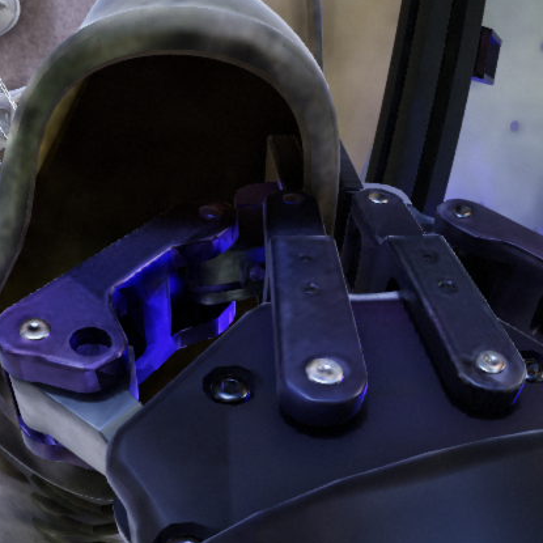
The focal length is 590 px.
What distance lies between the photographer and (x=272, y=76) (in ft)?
0.331

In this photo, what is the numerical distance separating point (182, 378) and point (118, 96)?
97 millimetres

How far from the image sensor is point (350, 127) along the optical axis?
0.767 feet

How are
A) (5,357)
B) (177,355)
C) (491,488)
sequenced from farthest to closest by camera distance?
(177,355)
(5,357)
(491,488)

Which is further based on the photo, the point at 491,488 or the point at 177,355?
the point at 177,355

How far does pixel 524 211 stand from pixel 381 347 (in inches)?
8.14

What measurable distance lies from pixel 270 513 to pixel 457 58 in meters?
0.195

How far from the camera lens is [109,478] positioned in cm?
7.4

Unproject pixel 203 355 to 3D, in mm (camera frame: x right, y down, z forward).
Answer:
(-11, 13, 92)

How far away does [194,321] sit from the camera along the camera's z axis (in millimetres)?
126

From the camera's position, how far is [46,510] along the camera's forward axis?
0.430ft

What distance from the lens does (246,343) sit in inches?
3.70

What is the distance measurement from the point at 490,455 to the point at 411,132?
0.178 meters

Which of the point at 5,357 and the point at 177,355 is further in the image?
the point at 177,355

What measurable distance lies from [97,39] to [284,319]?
0.058 m

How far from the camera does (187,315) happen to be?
0.127 meters

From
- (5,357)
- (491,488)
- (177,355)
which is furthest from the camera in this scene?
(177,355)

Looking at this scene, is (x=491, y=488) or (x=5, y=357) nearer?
(x=491, y=488)

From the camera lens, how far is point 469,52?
20.3cm

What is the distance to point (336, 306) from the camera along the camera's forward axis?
92mm

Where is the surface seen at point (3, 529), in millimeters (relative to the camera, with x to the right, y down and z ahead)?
(-79, 82, 156)

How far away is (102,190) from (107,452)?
103mm

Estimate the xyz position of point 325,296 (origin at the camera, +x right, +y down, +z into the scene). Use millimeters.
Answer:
(9, 4, 94)
